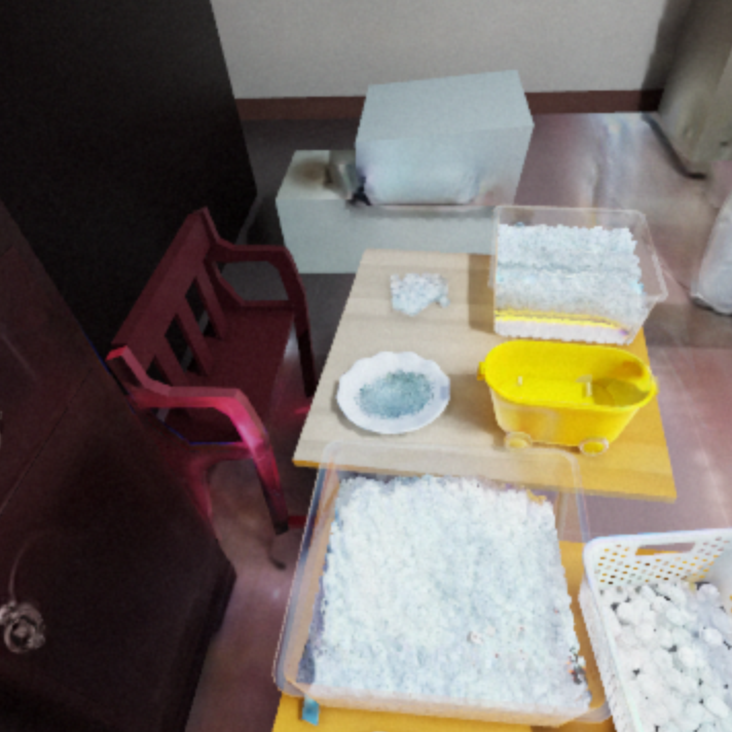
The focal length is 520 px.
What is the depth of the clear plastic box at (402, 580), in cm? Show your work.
True size ≈ 30.8 cm
Opposite edges: (294, 575), (600, 590)
Size in the image = √((600 − 294)² + (590 − 575)²) = 306 px
Depth = focal length × true size ÷ size in the image = 520 × 30.8 ÷ 306 = 52.3 cm
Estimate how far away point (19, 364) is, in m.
0.593
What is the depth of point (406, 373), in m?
0.915
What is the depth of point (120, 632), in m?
0.796
